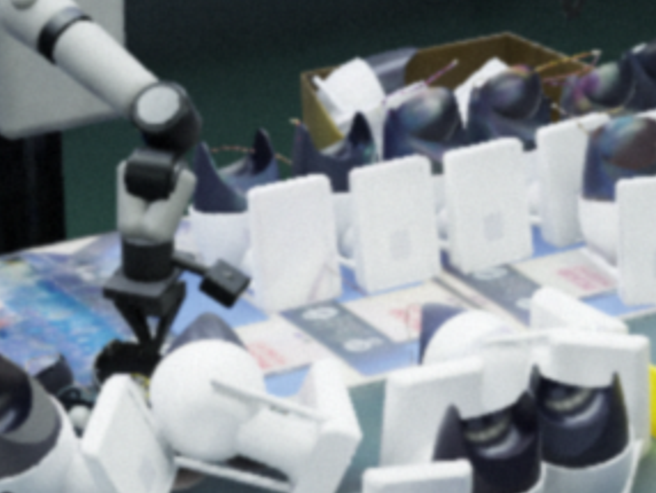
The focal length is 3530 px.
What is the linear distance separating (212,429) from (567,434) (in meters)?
0.349

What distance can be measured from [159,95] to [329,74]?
143.4 cm

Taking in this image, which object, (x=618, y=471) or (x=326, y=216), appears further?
(x=326, y=216)

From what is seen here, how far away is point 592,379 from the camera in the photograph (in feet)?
11.789

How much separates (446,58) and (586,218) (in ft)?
3.668

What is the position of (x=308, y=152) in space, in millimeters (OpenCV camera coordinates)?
(-23, -109, 4107)

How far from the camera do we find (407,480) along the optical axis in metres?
3.289

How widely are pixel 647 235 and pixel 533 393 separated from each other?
56.3cm

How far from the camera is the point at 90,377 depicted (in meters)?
3.835

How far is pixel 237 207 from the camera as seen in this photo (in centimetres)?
404.7

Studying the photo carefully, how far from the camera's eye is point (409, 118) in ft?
13.606

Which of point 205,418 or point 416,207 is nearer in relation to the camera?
point 205,418

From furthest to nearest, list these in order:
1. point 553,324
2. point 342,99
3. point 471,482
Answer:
1. point 342,99
2. point 553,324
3. point 471,482

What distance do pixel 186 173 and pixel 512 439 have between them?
48.2 centimetres

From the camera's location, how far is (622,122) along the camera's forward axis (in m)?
4.061

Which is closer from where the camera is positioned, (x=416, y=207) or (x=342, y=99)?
(x=416, y=207)

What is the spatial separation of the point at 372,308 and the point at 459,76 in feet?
4.100

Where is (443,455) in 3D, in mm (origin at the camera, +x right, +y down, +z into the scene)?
(112, 201, 3405)

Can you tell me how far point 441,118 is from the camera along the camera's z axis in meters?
4.151

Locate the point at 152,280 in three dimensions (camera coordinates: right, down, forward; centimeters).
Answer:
(-18.4, 3.6, 369.2)

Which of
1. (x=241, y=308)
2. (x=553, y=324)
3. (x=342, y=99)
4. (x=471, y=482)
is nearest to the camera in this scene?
(x=471, y=482)

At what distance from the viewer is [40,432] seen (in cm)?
344.2

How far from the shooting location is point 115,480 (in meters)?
3.406
